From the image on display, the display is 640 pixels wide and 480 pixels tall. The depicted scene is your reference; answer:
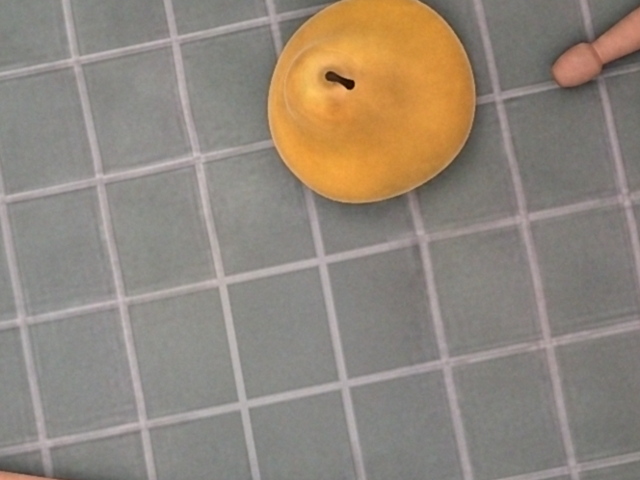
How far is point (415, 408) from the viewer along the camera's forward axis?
2.979 feet

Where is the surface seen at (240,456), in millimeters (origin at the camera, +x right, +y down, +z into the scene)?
(-30, 83, 912)

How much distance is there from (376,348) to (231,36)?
0.14 m

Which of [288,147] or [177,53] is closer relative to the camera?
[288,147]

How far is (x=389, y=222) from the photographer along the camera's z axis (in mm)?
915

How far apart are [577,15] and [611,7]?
1.3cm

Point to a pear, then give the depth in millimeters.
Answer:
(347, 129), 846 millimeters

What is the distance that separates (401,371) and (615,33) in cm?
15.1

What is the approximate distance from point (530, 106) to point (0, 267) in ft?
0.70

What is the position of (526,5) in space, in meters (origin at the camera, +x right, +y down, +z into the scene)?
(0.080, -0.090, 0.922)

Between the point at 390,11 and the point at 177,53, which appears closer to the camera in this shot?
the point at 390,11

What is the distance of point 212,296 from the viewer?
3.023 feet

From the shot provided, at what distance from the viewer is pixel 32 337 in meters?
0.93

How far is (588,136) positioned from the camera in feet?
2.99

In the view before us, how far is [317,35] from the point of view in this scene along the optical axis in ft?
2.84

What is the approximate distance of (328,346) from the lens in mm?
914

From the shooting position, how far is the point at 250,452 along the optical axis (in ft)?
2.99
